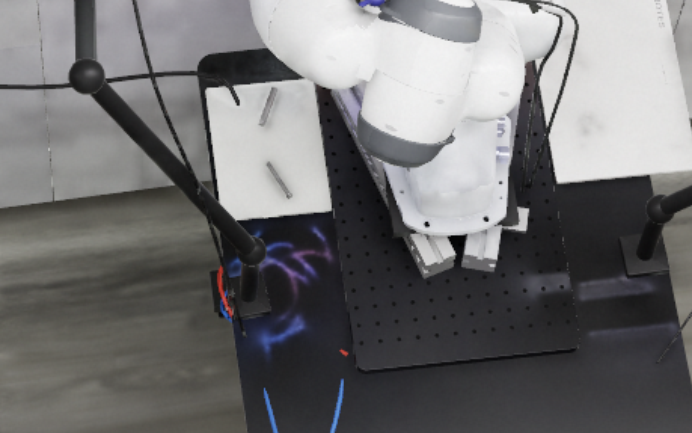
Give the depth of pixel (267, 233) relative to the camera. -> Approx. 4.19 metres.
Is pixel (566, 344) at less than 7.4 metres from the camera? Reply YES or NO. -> YES.
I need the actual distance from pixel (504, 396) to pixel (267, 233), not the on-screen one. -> Approx. 0.39 metres.
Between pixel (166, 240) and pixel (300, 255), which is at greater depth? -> Pixel (166, 240).
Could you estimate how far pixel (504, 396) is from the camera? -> Approx. 4.11 metres.
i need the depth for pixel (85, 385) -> Approx. 4.88 metres.
